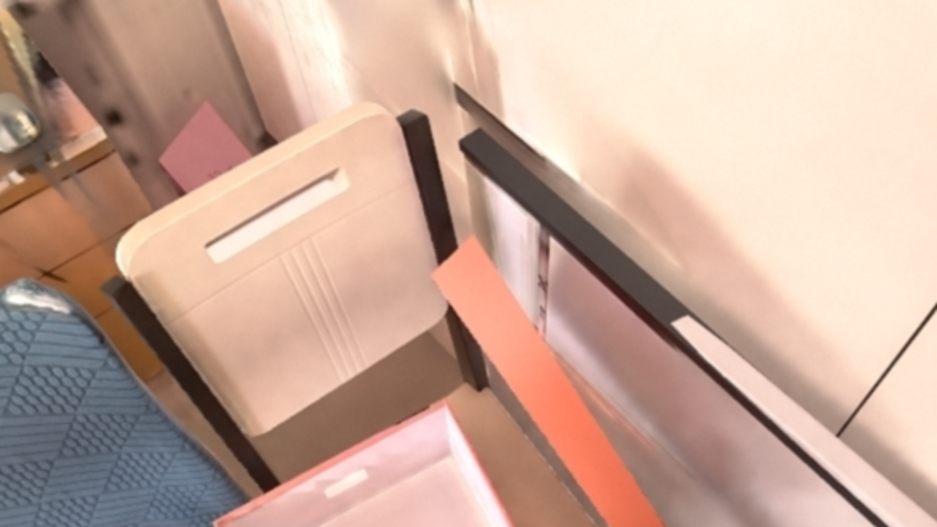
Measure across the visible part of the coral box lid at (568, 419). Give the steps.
Real size ≈ 4.0 cm
Edge pixels: (545, 435), (586, 408)
Apparent size = sqrt((586 - 545)^2 + (435 - 408)^2) = 49 px
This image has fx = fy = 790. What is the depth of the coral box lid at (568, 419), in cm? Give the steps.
Distance = focal length * real size / apparent size = 790 * 4.0 / 49 = 64.5 cm
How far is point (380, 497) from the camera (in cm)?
104.1
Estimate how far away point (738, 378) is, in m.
0.755
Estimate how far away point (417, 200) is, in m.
0.854
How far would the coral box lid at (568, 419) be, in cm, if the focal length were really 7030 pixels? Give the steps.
Distance = focal length * real size / apparent size = 7030 * 4.0 / 49 = 573.9 cm
